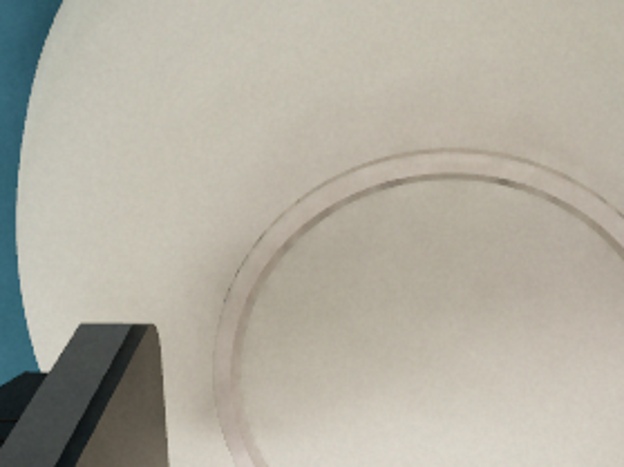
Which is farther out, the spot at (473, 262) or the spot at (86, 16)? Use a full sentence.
Out of the spot at (473, 262) and the spot at (86, 16), the one further from the camera is the spot at (86, 16).
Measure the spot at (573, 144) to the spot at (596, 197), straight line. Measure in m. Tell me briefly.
The spot at (573, 144) and the spot at (596, 197) are 0.006m apart.
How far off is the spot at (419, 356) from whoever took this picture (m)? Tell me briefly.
Measured from the camera, the spot at (419, 356) is 0.165m away.
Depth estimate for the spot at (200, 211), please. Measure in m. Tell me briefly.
Measured from the camera, the spot at (200, 211) is 0.166m away.
